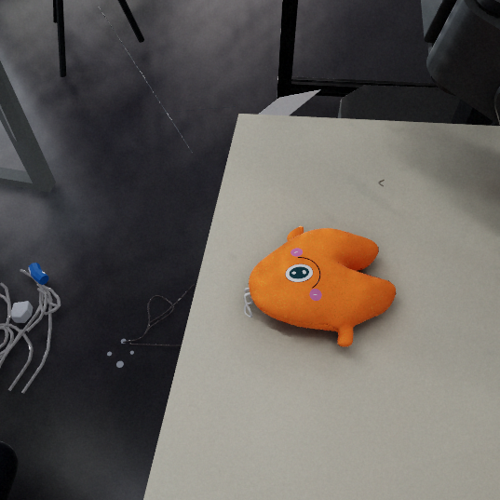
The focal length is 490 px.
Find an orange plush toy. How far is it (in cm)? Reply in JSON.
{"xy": [304, 267], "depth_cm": 36.3}
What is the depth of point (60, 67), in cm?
190.1
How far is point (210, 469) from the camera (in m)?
0.333
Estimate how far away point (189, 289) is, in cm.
132.3
